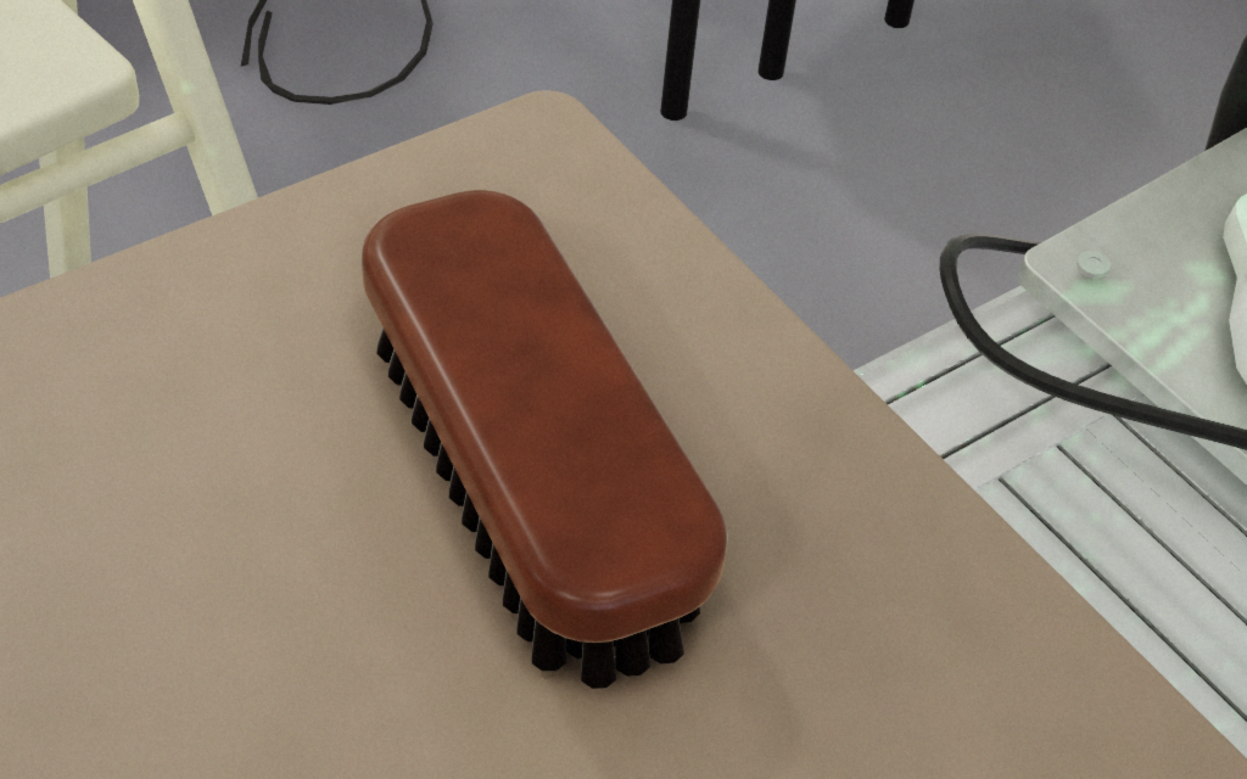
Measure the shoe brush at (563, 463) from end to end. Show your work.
Actual span: about 13.8 cm
Edge pixels: (430, 199), (665, 663)
Span in the image = sqrt((665 - 430)^2 + (663 - 199)^2) = 520 px
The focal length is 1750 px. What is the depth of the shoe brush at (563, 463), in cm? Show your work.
Distance from the camera = focal length * actual span / span in the image = 1750 * 13.8 / 520 = 46.4 cm
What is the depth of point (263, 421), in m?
0.462
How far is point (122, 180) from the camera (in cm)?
180.3
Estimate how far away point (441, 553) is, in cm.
43.8
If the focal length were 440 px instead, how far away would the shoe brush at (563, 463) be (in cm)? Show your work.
Distance from the camera = focal length * actual span / span in the image = 440 * 13.8 / 520 = 11.7 cm
